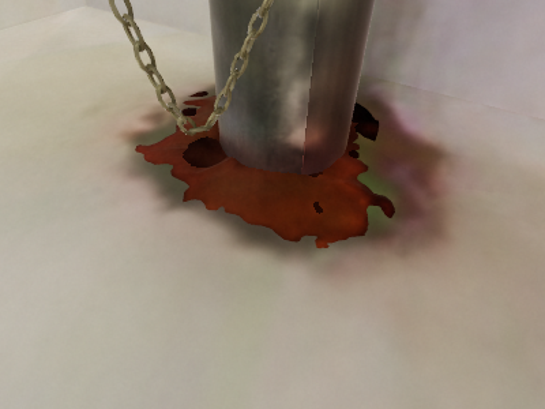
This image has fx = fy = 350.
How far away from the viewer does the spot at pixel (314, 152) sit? roughly 17.0cm
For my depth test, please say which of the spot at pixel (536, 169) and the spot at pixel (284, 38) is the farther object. the spot at pixel (536, 169)
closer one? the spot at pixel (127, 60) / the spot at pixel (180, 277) the spot at pixel (180, 277)
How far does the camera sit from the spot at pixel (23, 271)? roughly 13.7cm
